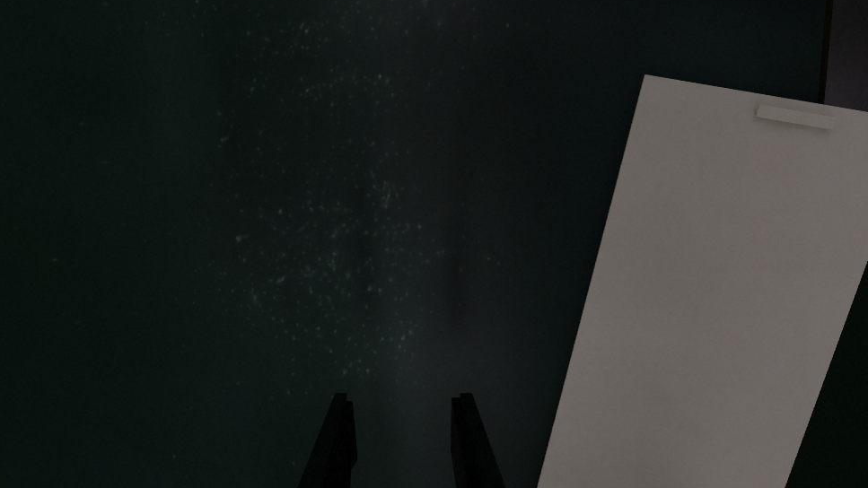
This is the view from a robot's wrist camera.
[request] which direction should the robot hand go, and how much, to face the small thin strip at (813, 120) straight on
Measure in cm. Round it.
[reply] right by 15 cm; up by 10 cm
[request] If we only count the gripper's forward direction, how far is the small thin strip at (813, 120) from the fingertips? Measure in cm. Round it.
[reply] 3 cm
[request] Could you work out the full three-part move from my fingertips to the white card at (747, 225)? Measure in cm. Round it.
[reply] right by 14 cm; up by 6 cm; forward by 4 cm
[request] I wonder which is closer to the gripper fingertips, the surface at (526, 477) or the surface at (523, 5).
[reply] the surface at (526, 477)
